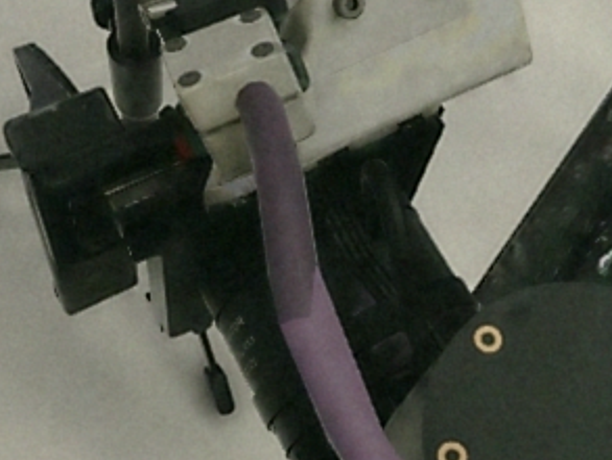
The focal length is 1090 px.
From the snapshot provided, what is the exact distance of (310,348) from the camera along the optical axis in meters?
0.132

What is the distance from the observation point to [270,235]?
0.467 feet

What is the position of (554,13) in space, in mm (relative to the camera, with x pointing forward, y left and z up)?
(611, -142, 124)

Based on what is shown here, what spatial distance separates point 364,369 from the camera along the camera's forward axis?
24.1 cm

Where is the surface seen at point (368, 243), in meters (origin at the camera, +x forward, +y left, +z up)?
(0.247, -0.014, -0.003)

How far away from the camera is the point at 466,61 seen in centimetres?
20.1

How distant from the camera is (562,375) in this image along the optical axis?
0.578ft

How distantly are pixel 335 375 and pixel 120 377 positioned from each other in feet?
1.298

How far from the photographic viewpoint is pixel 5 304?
52.1 cm

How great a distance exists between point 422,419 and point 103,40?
44.0 centimetres

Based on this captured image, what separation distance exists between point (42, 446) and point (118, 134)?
0.301 m

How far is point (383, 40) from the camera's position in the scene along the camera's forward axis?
7.63 inches

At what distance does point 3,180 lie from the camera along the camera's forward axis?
21.35 inches

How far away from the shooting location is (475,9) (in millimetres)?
199

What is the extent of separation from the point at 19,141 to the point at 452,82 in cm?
8.9

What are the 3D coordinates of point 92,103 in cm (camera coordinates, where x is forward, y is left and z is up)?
(23.4, 4.4, 2.6)
